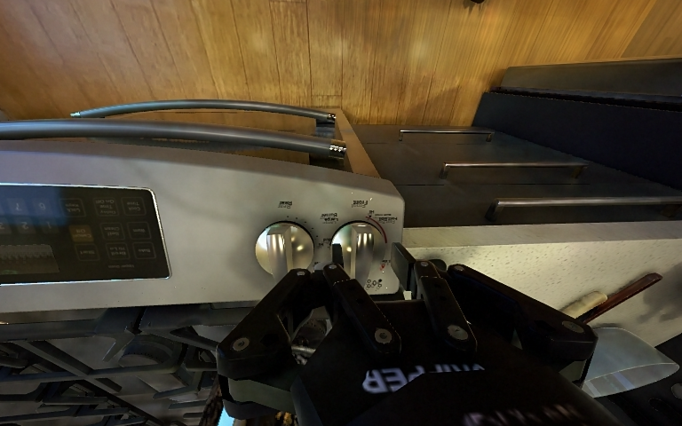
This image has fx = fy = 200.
Query: In gripper terms, how much left/right and up/down until the tool tip points at the range knob located at (297, 246)? Answer in a sentence.
Result: Translate 5.7 cm to the left and 0.1 cm up.
Query: Tell me which way, left or right, the TCP should go for the black stove grate located at (120, 323). Tell me briefly.
Result: Left, as far as I can tell.
Query: how far ahead along the gripper direction is the black stove grate located at (120, 323)
Tell me briefly.
Result: Still 3.2 cm.
Query: Would point (136, 354) remain out ahead of the end effector after it moves 5 cm forward?
Result: Yes.
Query: What's the planar correction from the current tool axis to point (237, 213)? Tell me briefly.
Result: Roughly 11.3 cm to the left and 2.8 cm up.
Query: Estimate the camera's range to the range knob located at (297, 246). Tell me briefly.
Result: Somewhere near 18.0 cm.
